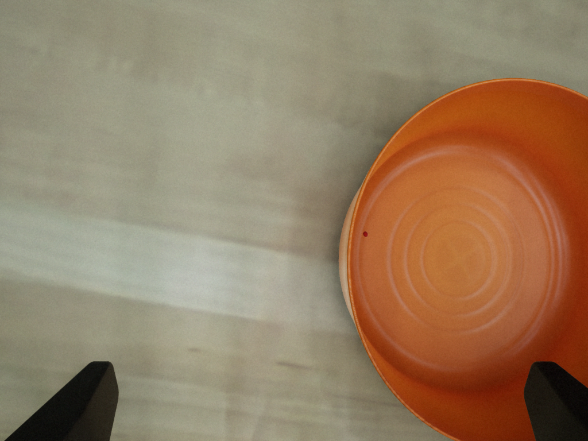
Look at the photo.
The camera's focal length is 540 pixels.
> How far off is the point at (231,91) from whoever took this picture?
20.3 centimeters.
> Give me the depth of the point at (450,207).
21.5 centimeters.
> What depth does the camera see the point at (170,354) at?
19.5 centimeters.
> Please tell me the depth of the point at (300,232) as seen from the camera.
20.6 centimeters.
> how far is it the point at (529,145) to the point at (300,232)
9.5 centimeters.
> More than 10 centimeters between the camera and the point at (529,145)?
Yes.
> What is the distance between the camera and the point at (559,153)?
20.5 centimeters.
> camera to the point at (217,57) distance pls
20.3 centimeters.
